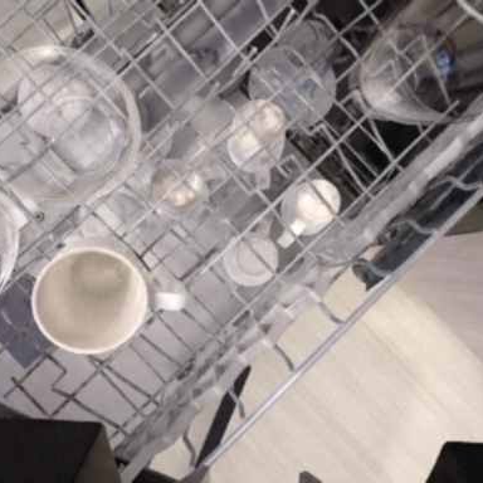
Determine if the end effector, advanced 0.4 m along its pointing direction, would still be short of the white cup @ [78, 311]. Write 1 for yes and 0 for no.
0
Figure out the distance from the fingertips to the surface at [151, 433].
The gap is 0.15 m.
Along the approach vector, what's the offset from the TCP to the dishwasher rack @ [205, 61]?
0.38 m forward.
If the gripper moves 0.13 m in the direction it points, is it still short of the clear glass container @ [47, 122], or not? Write 1 for yes and 0 for no.
1
how to center the jaws on the clear glass container @ [47, 122]? left or right, up or down, how much
Go 0.17 m left and 0.08 m up.
